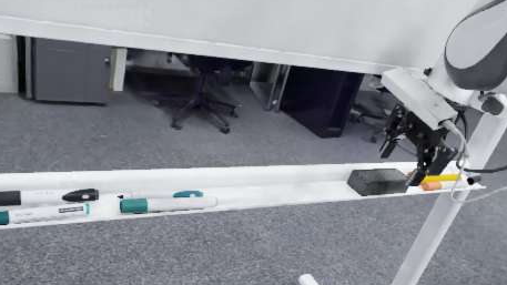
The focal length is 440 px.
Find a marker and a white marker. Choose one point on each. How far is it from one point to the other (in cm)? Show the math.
Marker: at (92, 193), depth ≈ 59.0 cm
White marker: at (190, 203), depth ≈ 62.8 cm
Offset in the image plane ≈ 12.8 cm
Depth offset = 62.8 - 59.0 = 3.8 cm
Straight-line distance = √(offset in the image plane² + depth offset²) = √(12.8² + 3.8²) = 13.4 cm
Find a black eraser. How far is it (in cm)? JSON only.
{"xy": [371, 180], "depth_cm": 80.7}
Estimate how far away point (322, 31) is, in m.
0.64
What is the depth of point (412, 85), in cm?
67.0
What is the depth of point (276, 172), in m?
0.77
